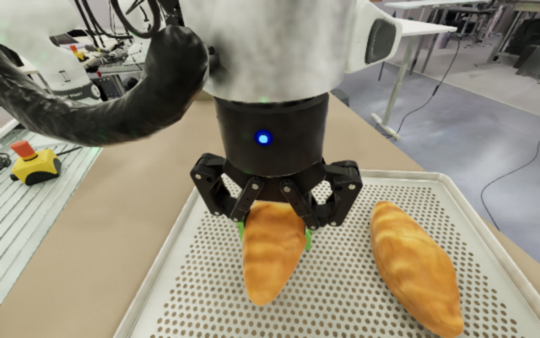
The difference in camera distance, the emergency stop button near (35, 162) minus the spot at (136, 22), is -0.961 m.
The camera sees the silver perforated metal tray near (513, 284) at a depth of 0.237 m.
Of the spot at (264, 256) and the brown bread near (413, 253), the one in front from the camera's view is the spot at (264, 256).
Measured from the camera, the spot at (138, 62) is 1.624 m away.
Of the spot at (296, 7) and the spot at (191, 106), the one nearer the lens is the spot at (296, 7).
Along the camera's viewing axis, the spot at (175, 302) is 0.236 m out.
